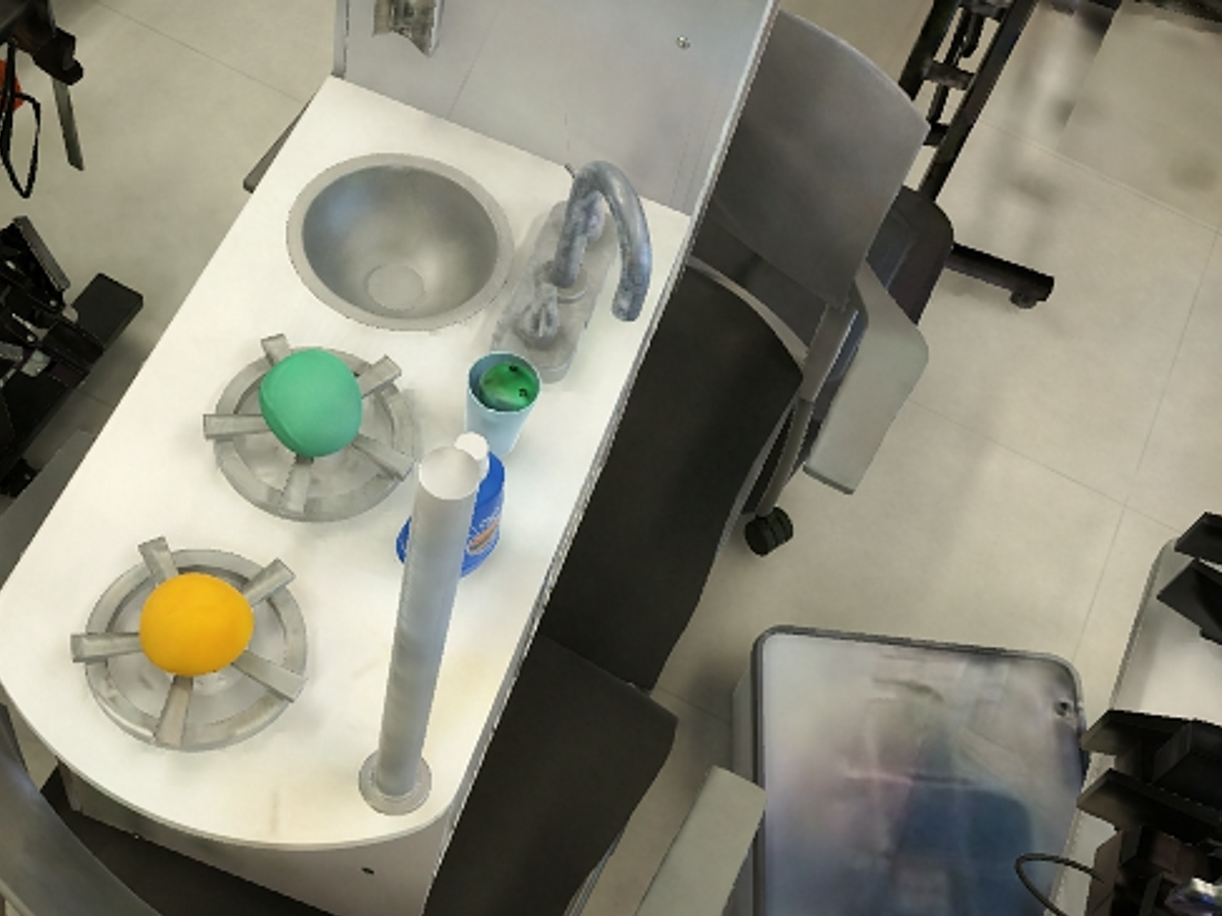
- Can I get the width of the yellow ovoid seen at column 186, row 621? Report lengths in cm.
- roughly 6.2 cm
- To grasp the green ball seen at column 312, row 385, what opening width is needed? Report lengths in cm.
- roughly 6.2 cm
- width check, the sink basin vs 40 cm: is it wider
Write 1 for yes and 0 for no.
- 0
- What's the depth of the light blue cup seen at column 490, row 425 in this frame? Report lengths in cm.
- roughly 101.5 cm
